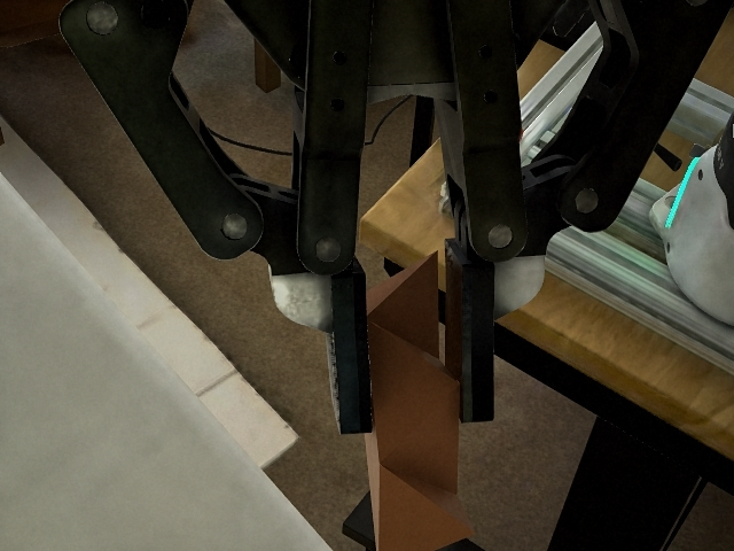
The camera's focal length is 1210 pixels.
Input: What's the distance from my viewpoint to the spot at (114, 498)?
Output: 0.32 metres
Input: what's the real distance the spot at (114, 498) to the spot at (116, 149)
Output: 1.81 metres
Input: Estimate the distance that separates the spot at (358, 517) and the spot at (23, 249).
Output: 1.19 metres
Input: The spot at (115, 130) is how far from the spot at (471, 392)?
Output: 1.92 metres
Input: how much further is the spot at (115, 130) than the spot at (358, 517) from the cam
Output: 0.58 metres
